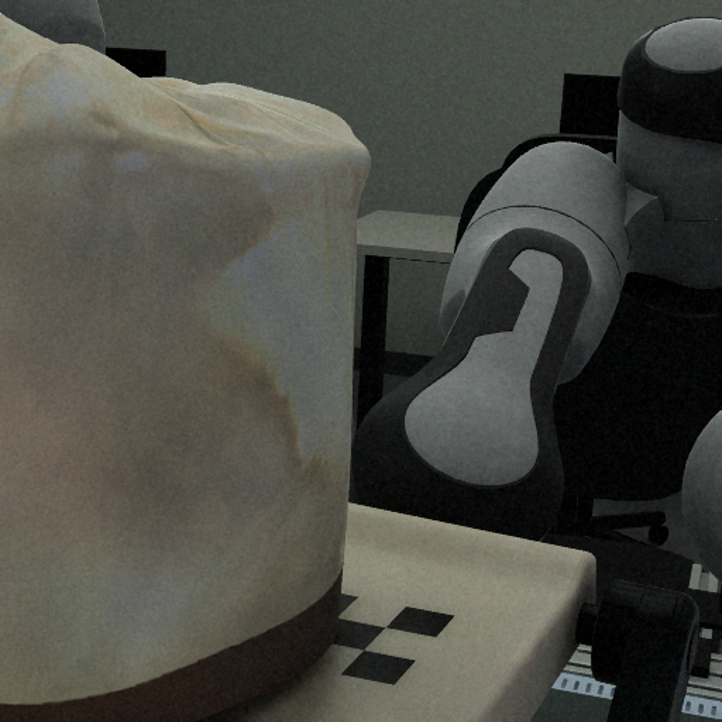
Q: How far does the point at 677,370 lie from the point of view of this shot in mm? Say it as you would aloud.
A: Two thousand two hundred nine millimetres.
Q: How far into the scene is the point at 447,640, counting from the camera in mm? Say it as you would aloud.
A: Two hundred ninety-six millimetres.
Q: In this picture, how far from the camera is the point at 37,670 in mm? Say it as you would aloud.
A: Two hundred thirty-three millimetres.
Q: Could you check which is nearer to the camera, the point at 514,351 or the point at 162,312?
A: The point at 162,312.
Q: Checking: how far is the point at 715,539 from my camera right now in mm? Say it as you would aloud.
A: Six hundred fifty-three millimetres.
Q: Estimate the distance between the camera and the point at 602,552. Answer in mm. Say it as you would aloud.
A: Two thousand two hundred forty millimetres.
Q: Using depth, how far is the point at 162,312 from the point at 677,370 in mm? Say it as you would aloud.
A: Two thousand sixty-four millimetres.
